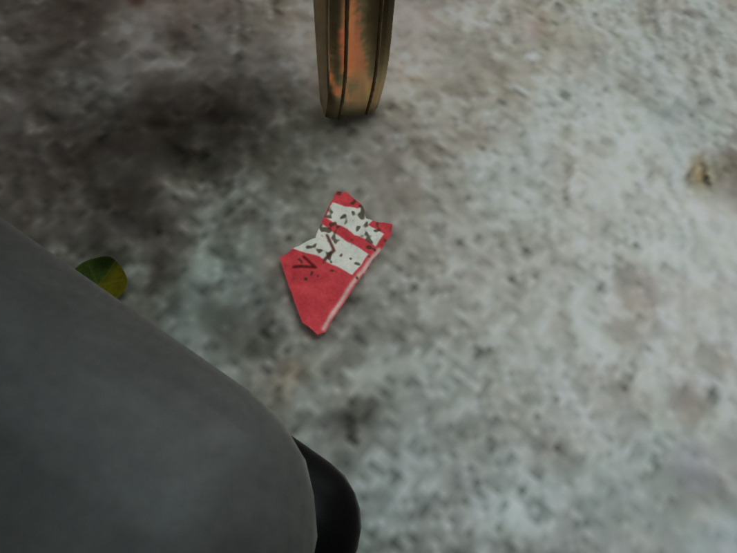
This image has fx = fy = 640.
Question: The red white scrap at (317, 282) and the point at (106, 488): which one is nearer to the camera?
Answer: point at (106, 488)

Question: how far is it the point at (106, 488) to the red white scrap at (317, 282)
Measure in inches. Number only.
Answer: 9.1

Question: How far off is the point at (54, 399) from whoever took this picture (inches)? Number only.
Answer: 5.1

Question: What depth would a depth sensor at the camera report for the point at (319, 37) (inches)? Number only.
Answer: 14.1

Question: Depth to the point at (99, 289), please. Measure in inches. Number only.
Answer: 6.5

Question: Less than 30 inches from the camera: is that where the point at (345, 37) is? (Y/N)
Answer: Y

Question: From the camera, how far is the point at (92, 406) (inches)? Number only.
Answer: 5.2

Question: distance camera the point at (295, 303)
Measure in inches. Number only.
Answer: 13.5

